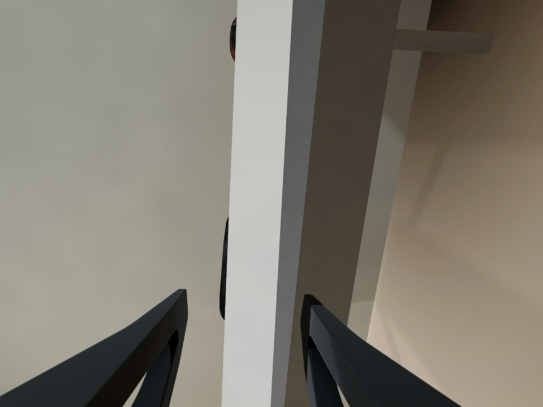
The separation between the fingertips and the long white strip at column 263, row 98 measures three inches.
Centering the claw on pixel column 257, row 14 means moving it zero inches right and four inches up.
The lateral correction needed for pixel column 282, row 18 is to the right.
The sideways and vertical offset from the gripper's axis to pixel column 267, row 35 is zero inches right and four inches up.
